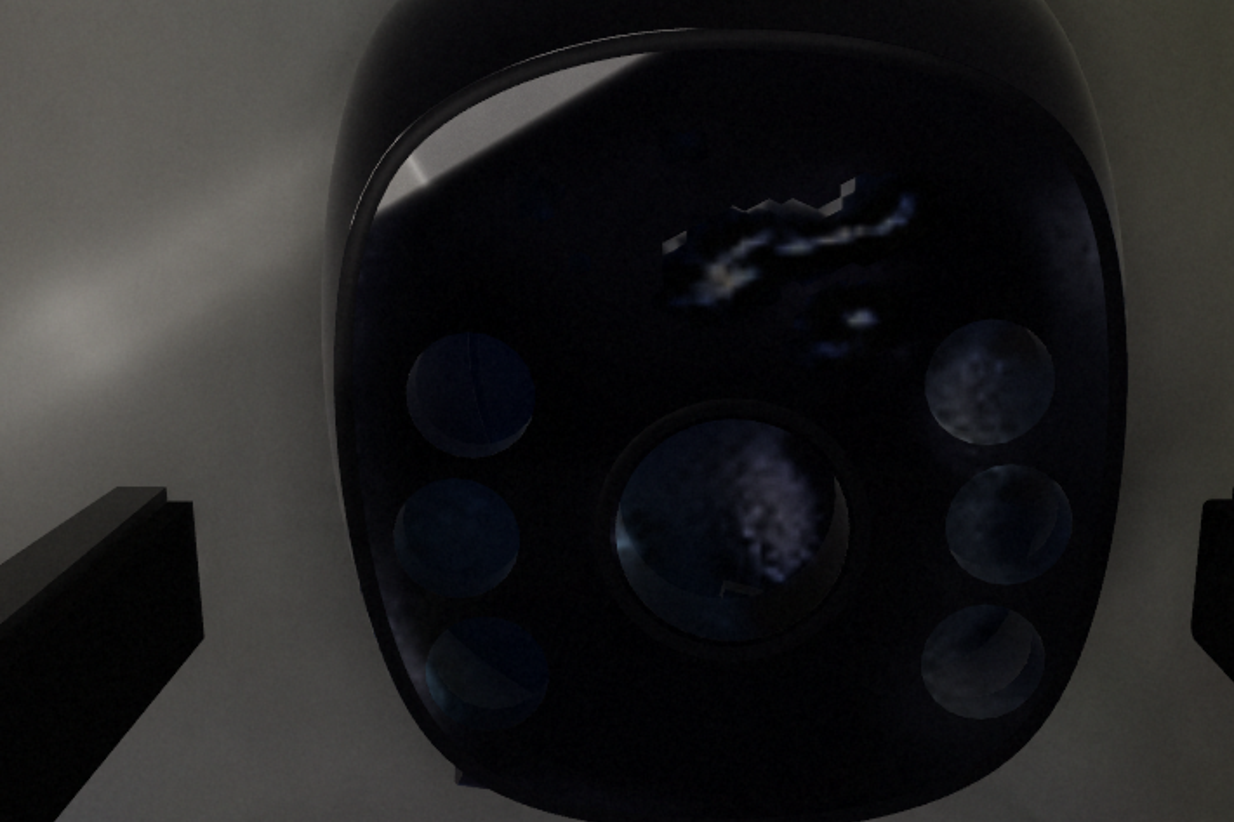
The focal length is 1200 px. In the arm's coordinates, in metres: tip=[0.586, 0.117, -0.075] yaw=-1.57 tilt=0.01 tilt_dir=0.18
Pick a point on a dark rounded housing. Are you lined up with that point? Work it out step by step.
Dark rounded housing: at (786, 417)
Where the gripper would land: (697, 536)
Error right in the picture ≈ 0.008 m
Error up in the picture ≈ 0.011 m
Picture right, in the arm's axes = (cos(yaw), sin(yaw)) = (cos(-1.57), sin(-1.57)) = (0.001, -1.000)
Picture up, in the arm's axes = (-sin(yaw), cos(yaw)) = (1.000, 0.001)
Move = error right × picture right + error up × picture up = 0.008 × (0.001, -1.000) + 0.011 × (1.000, 0.001) = (0.011, -0.008) m
New position = tip + move = (0.586, 0.117) + (0.011, -0.008) = (0.597, 0.109) m
Distance to move = √(0.011² + (-0.008)²) = 0.014 m
Lined up (within 0.02 m)? 0.014 < 0.02, so yes
